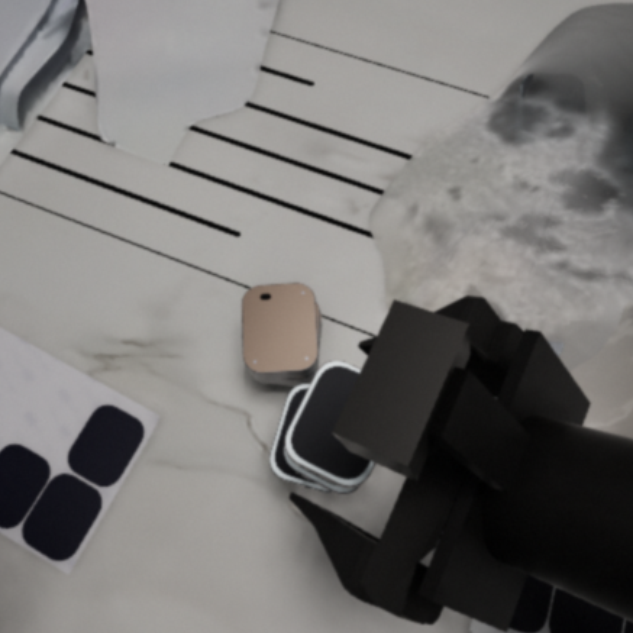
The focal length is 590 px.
How far from the camera would you say the spot at pixel (433, 610) is (inches)? Use a full sentence. Measured from the camera, the spot at pixel (433, 610) is 9.9 inches away.
I'm wondering how far the spot at pixel (252, 426) is from the spot at pixel (102, 454). I need it in inches. Use a full sentence. The spot at pixel (102, 454) and the spot at pixel (252, 426) sit about 4.1 inches from each other.
What's the straight distance from the spot at pixel (277, 600) over to the spot at pixel (255, 7) (inches)? Use a full sentence. The vector from the spot at pixel (277, 600) to the spot at pixel (255, 7) has a length of 18.2 inches.
Looking at this photo, what's the depth of the spot at pixel (102, 454) (inches)? Use a full sentence. The camera is separated from the spot at pixel (102, 454) by 15.8 inches.
Give me the depth of the spot at pixel (49, 141). I need it in inches. Use a full sentence. From the viewpoint of this photo, the spot at pixel (49, 141) is 19.2 inches away.
Depth of the spot at pixel (255, 7) from the viewer (inches)? Use a full sentence. Looking through the camera, the spot at pixel (255, 7) is about 20.1 inches away.
Which one's nearer, the spot at pixel (504, 61) or the spot at pixel (252, 426)? Use a full sentence. Between the spot at pixel (504, 61) and the spot at pixel (252, 426), the one closer to the camera is the spot at pixel (252, 426).
